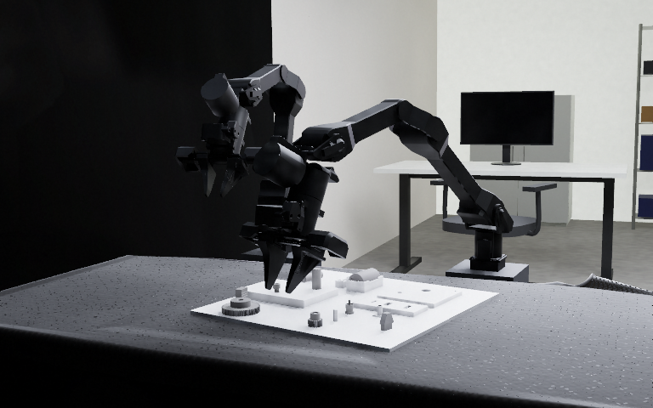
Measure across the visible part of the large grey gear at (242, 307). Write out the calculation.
Actual span ≈ 6.4 cm
Edge pixels: (221, 307), (259, 307)
Span in the image = 259 - 221 = 38 px
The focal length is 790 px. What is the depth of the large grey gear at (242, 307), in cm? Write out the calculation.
Depth = focal length · actual span / span in the image = 790 · 6.4 / 38 = 133.1 cm
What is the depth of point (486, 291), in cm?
141.1
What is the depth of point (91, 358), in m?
1.153
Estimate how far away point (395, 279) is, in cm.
154.9
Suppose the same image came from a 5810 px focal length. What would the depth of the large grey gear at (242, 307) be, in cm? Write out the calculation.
Depth = focal length · actual span / span in the image = 5810 · 6.4 / 38 = 978.5 cm
